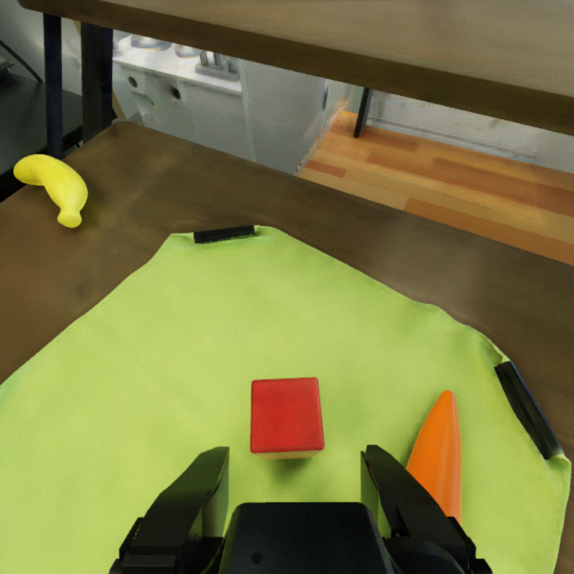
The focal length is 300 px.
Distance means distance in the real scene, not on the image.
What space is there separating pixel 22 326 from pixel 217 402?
153mm

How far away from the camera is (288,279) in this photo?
0.755ft

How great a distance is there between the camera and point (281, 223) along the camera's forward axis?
0.263m

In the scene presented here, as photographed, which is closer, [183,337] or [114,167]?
[183,337]

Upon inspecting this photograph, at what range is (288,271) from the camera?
0.234 metres

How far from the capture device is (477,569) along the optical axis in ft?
0.257

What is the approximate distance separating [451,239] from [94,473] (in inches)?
11.55

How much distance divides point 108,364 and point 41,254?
12.5 centimetres

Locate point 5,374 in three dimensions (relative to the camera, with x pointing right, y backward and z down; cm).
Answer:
(-18.2, -19.6, 5.6)

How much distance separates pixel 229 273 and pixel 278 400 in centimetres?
12.8

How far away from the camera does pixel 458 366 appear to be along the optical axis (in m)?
0.194

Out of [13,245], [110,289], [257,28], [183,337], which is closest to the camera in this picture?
[257,28]

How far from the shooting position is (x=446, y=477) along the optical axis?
0.473 ft

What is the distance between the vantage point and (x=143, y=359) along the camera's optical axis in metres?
0.198

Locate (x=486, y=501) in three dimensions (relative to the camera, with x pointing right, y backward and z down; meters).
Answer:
(0.103, -0.157, 0.111)

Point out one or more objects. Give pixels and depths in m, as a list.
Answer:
- yellow banana (68,183): 0.254 m

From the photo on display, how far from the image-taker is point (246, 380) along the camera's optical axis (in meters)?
0.190

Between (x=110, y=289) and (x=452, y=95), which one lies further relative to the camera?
(x=110, y=289)
